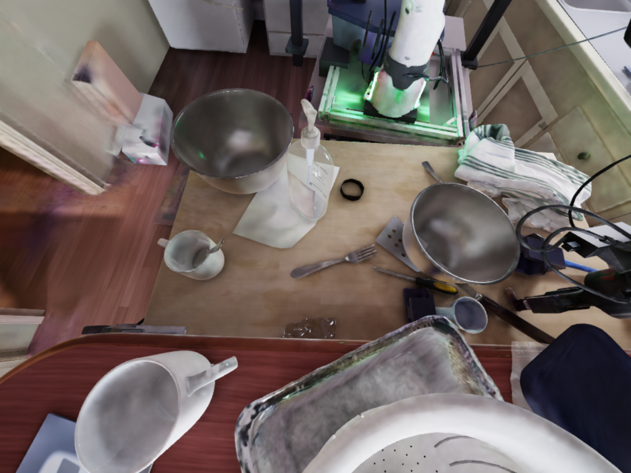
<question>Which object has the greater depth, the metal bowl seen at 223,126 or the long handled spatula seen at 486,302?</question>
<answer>the metal bowl</answer>
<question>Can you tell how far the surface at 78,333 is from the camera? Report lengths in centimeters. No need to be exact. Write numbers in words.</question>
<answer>one hundred twenty-three centimetres</answer>
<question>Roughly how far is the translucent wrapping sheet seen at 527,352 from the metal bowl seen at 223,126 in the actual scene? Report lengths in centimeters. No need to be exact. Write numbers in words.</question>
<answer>seventy-four centimetres</answer>
